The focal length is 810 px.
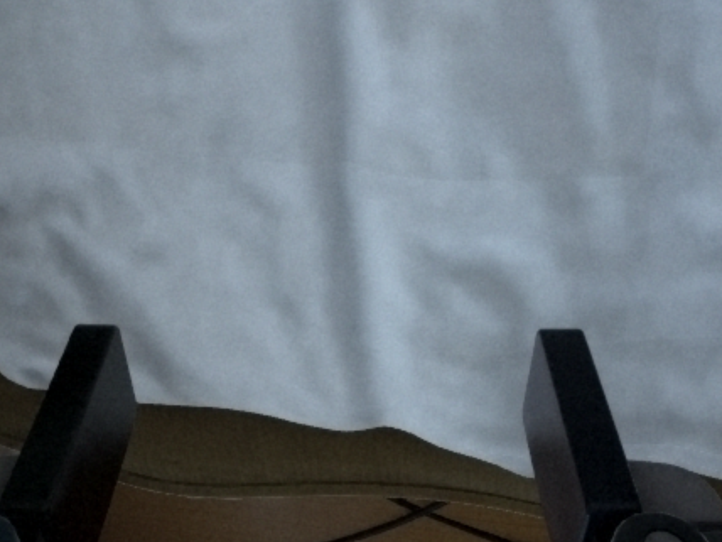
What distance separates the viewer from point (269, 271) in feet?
0.727

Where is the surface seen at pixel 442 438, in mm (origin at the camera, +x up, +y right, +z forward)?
(-46, 23, 224)

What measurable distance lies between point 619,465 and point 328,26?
125mm

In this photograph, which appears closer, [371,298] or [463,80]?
[463,80]

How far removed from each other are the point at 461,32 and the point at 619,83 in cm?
3.6

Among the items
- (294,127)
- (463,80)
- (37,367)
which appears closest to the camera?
(463,80)

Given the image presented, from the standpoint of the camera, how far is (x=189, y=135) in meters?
0.212

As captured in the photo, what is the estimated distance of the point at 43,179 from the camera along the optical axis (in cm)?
24.7

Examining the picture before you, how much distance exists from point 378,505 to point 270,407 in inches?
34.57

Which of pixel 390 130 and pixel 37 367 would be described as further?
pixel 37 367

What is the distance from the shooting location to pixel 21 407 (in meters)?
0.315

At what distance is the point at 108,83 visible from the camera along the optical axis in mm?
212

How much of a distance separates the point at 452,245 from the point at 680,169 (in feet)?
0.179

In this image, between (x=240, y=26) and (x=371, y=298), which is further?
(x=371, y=298)

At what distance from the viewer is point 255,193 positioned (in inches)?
8.36

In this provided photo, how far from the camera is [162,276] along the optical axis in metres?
0.242

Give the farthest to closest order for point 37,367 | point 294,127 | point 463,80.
point 37,367 > point 294,127 > point 463,80

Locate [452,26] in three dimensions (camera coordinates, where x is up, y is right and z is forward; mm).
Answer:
(53, 20, 175)

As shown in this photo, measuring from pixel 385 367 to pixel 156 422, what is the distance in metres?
0.106

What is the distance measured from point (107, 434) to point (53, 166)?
135 millimetres

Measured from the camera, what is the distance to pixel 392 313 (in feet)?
0.694

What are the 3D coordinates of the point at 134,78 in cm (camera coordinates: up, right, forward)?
(5.0, -5.8, 20.9)

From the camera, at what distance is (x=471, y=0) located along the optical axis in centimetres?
17.3
